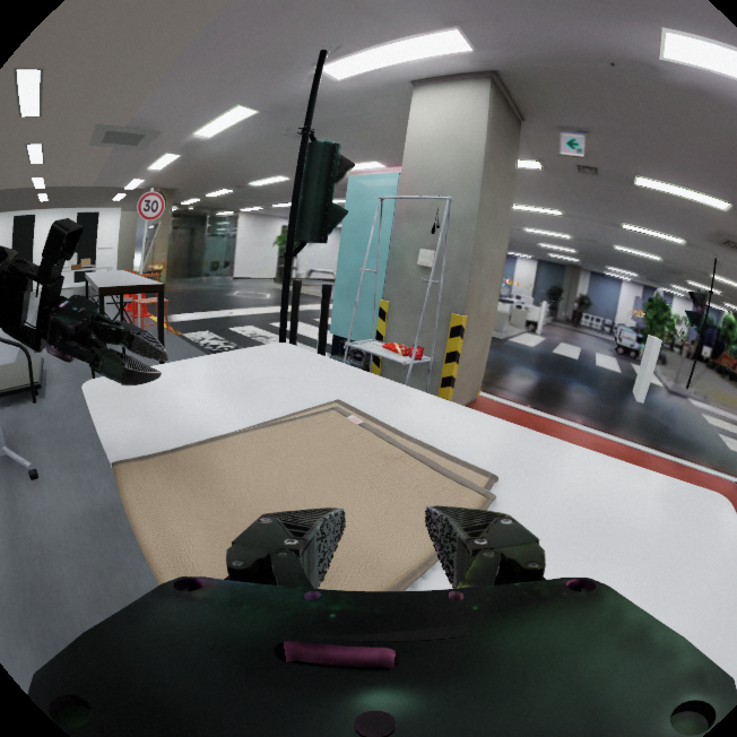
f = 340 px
Is pixel (553, 530) or is the rack at pixel (412, 362) the farther one from the camera?
Answer: the rack at pixel (412, 362)
Depth estimate for pixel (22, 311), please.
Answer: about 270 mm
Less than 120 mm between the lens and pixel (719, 547)?
Answer: no
How far away does pixel (401, 518) sit from the point where this was shot?
Answer: about 345 mm
So which is further, pixel (625, 556) or pixel (311, 545)?
Answer: pixel (625, 556)
